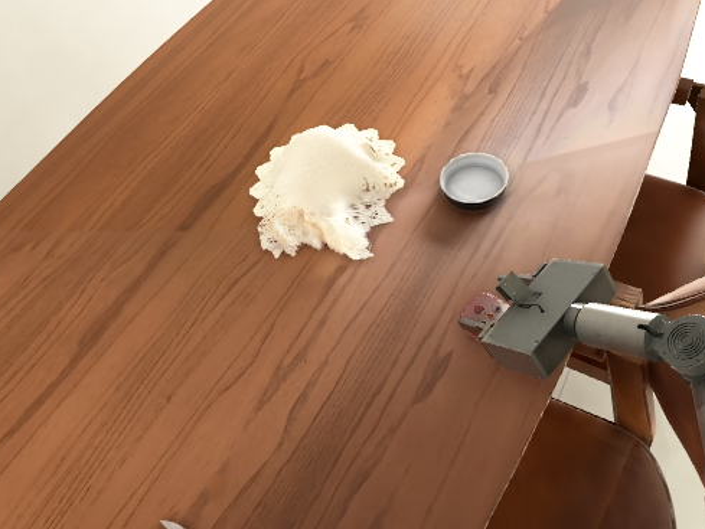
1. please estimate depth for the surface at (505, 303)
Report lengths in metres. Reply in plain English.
The depth of the surface at (505, 303) is 0.857 m.
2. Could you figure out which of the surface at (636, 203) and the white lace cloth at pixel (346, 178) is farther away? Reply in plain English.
Between the surface at (636, 203) and the white lace cloth at pixel (346, 178), the one lying at greater depth is the surface at (636, 203).
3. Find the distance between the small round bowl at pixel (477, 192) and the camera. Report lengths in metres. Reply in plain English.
In this image, the depth of the small round bowl at pixel (477, 192) is roughly 1.009 m.
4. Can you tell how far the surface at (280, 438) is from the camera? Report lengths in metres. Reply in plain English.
The distance between the camera and the surface at (280, 438) comes out to 0.835 m.
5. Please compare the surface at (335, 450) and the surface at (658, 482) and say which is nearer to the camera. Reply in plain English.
Comparing the surface at (335, 450) and the surface at (658, 482), the smaller distance from the camera belongs to the surface at (335, 450).
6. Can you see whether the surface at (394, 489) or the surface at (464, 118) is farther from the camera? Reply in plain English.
Of the surface at (394, 489) and the surface at (464, 118), the camera is farther from the surface at (464, 118).
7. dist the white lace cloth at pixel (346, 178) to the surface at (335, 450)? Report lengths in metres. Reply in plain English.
The vector from the white lace cloth at pixel (346, 178) to the surface at (335, 450) has a length of 0.440 m.
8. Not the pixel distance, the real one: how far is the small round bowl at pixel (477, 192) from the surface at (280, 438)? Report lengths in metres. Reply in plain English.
Measured in 3D, the distance from the small round bowl at pixel (477, 192) to the surface at (280, 438) is 0.494 m.
